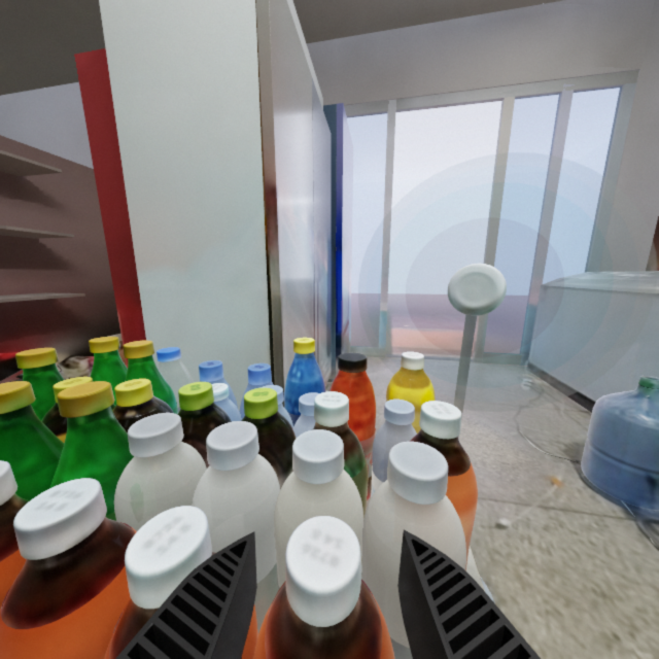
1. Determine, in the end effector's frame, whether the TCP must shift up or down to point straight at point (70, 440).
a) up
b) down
b)
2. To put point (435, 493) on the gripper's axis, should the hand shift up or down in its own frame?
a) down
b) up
a)
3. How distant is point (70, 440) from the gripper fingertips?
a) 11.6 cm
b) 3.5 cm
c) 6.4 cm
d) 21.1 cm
d)
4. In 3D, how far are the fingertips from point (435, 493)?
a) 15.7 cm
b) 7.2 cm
b)
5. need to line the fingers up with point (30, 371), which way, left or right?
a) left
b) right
a)
